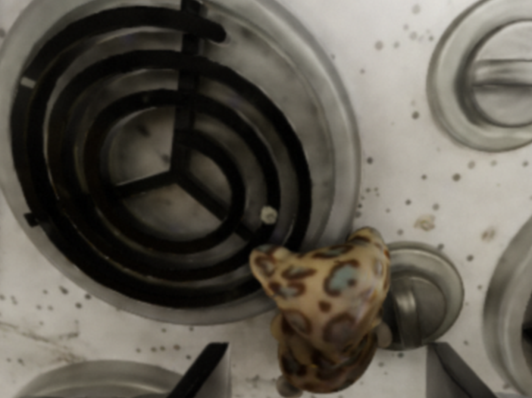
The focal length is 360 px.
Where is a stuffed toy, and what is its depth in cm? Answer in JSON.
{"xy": [325, 348], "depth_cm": 11.8}
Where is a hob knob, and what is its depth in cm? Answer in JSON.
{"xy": [522, 69], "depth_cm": 10.8}
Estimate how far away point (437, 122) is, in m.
0.133
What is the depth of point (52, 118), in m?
0.113
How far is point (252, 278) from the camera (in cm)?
13.6
